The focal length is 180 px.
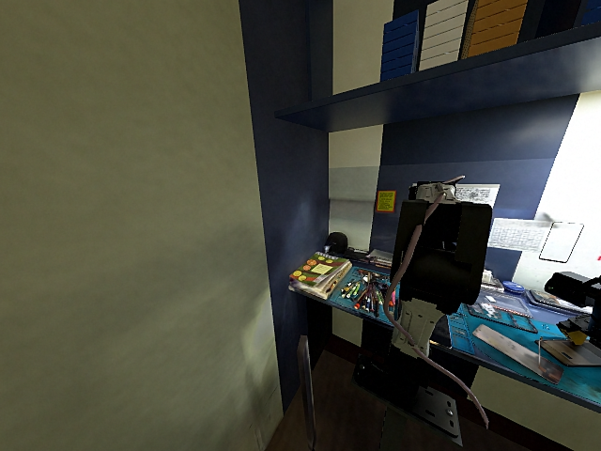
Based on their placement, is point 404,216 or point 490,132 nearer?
point 404,216

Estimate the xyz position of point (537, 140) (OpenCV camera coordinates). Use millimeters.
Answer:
(799, -286, 594)

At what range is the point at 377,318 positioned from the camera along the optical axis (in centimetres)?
61.8

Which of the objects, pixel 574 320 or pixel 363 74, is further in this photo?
pixel 363 74

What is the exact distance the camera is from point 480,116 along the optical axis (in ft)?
2.12

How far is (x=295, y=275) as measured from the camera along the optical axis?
81.0cm

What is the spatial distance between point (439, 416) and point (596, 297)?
1.515 ft

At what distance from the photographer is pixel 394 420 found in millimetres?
424

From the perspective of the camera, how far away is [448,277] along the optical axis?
8.32 inches

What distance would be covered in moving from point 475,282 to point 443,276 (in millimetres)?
28

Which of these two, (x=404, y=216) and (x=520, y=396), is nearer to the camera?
(x=404, y=216)

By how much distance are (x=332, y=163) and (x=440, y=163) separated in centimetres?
48.7

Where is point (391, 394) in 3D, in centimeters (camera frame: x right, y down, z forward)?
(20.2, 37.7, 39.4)

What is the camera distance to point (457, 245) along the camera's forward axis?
0.690ft

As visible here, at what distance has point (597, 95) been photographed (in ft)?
1.69

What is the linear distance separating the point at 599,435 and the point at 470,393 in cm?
114.5

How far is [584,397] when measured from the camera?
39.2 cm
